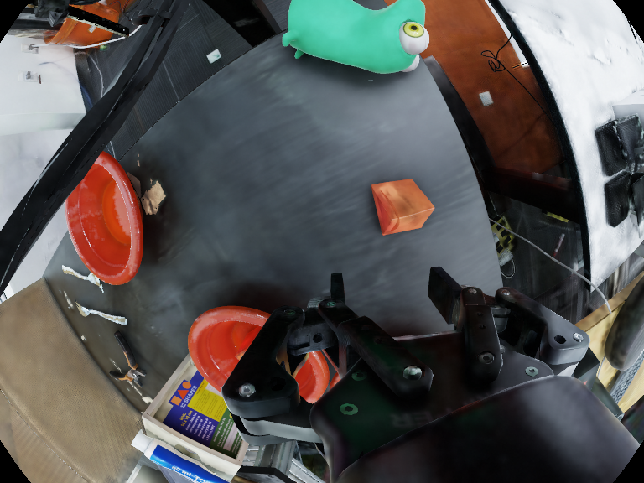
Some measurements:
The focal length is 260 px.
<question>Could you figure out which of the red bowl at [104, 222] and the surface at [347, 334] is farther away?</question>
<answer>The red bowl at [104, 222].</answer>
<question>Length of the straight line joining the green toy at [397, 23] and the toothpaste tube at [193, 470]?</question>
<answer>I get 51.7 centimeters.</answer>
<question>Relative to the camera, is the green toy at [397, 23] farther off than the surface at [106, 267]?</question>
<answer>No.</answer>
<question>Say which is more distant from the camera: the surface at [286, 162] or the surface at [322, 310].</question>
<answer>Looks like the surface at [286, 162].</answer>
